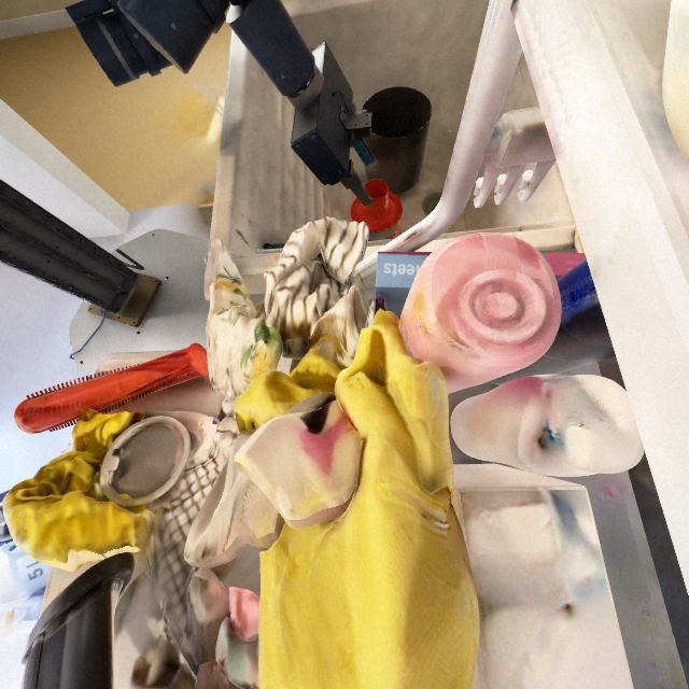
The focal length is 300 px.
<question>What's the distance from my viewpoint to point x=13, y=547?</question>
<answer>~97.7 cm.</answer>
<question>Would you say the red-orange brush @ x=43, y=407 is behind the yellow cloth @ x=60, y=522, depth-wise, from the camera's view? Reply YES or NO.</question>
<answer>YES.</answer>
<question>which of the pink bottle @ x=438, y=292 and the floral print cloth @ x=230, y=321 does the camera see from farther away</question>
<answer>The floral print cloth.</answer>
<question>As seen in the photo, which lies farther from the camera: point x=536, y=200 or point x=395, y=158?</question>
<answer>Point x=395, y=158.</answer>
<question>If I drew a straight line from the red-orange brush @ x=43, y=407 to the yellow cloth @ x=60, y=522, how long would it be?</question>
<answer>~15.7 cm.</answer>
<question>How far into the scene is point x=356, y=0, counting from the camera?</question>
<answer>~54.6 cm.</answer>
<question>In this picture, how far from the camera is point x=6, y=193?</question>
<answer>~60.5 cm.</answer>
